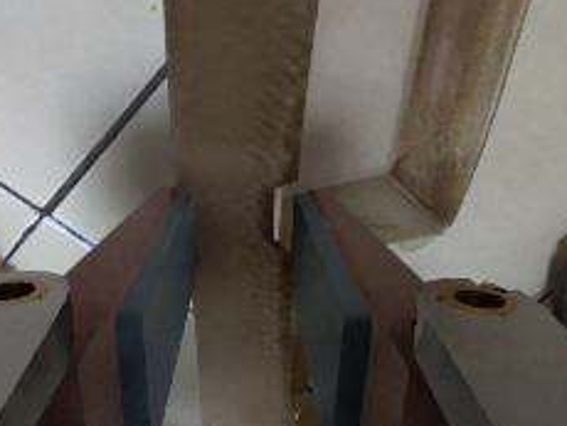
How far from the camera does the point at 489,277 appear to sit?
42.4cm

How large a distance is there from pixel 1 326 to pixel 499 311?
1.47 inches

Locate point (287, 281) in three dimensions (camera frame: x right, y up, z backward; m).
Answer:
(0.000, -0.015, -0.107)

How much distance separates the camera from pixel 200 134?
9.8cm

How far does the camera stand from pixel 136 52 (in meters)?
0.278

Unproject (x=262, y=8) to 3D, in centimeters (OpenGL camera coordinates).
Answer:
(-0.4, 2.9, -8.6)

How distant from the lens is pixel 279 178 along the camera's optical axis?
9.6 cm

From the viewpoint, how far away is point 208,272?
0.114m

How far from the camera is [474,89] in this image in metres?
0.252

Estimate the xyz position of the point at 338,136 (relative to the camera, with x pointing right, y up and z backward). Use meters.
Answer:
(0.026, 0.035, -0.275)

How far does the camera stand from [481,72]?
24.7cm

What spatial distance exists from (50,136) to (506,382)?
0.286 meters

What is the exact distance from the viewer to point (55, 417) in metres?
0.039

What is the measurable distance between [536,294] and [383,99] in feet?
0.870

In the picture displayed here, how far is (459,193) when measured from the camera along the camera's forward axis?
27.0 cm
